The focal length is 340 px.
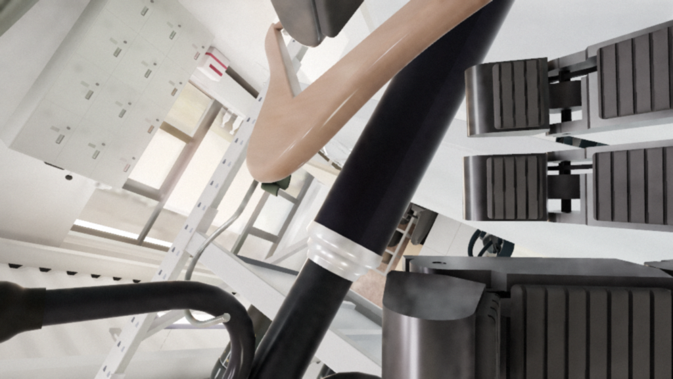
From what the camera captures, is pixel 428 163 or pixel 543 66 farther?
pixel 428 163

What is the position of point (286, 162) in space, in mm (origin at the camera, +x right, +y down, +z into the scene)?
(-21, -12, 146)

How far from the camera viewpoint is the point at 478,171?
0.387ft

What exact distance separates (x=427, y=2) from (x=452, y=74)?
106 millimetres

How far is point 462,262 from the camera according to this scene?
0.07 metres

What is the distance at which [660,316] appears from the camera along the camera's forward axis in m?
0.06

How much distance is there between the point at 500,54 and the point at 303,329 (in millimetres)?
985

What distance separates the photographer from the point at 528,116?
0.353ft

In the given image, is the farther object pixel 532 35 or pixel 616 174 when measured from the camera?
pixel 532 35

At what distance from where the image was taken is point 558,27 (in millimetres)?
780

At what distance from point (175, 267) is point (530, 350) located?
2.845ft

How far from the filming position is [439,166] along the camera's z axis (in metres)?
0.74

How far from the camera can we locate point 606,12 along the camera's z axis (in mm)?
697

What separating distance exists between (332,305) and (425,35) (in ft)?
0.49

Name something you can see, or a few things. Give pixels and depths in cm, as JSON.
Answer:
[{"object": "light brown clothes hanger", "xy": [340, 89], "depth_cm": 12.9}]

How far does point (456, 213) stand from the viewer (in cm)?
106.0

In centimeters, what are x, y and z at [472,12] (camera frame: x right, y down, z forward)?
(4.2, -5.4, 10.5)

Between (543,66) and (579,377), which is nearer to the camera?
(579,377)
